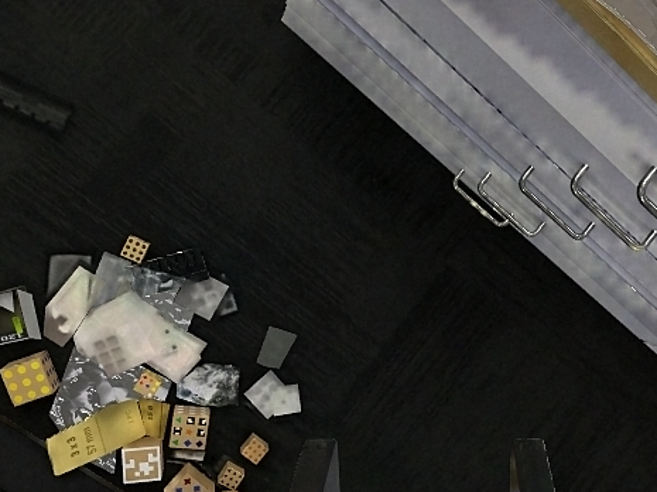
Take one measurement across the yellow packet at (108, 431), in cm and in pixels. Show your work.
Actual size ≈ 18.3 cm
Endpoints: (48, 452), (169, 410)
Size in pixels = sqrt((169 - 48)^2 + (452 - 410)^2) = 128 px
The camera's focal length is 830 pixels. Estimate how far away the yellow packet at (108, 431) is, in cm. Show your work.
Depth = focal length * actual size / size in pixels = 830 * 18.3 / 128 = 118.7 cm
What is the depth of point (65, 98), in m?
1.222
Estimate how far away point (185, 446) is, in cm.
126.7
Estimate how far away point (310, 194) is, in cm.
133.3
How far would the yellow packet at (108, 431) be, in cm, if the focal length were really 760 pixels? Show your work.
Depth = focal length * actual size / size in pixels = 760 * 18.3 / 128 = 108.7 cm
